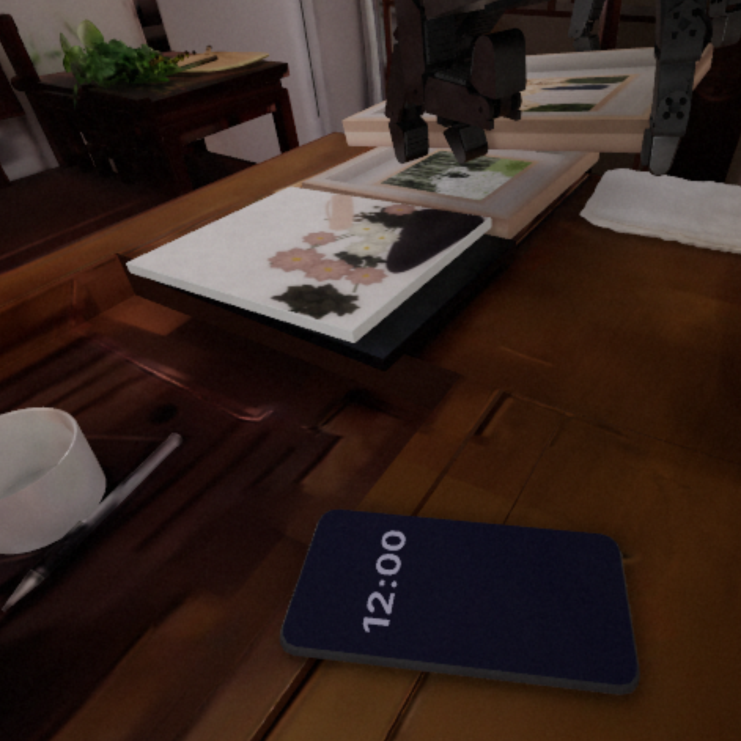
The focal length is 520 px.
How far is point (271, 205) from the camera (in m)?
0.540
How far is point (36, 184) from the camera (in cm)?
127.9
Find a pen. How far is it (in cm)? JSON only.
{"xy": [107, 508], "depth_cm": 33.0}
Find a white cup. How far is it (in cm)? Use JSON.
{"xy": [40, 452], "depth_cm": 35.3}
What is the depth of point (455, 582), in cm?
24.0
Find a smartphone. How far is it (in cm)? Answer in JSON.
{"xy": [567, 590], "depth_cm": 23.7}
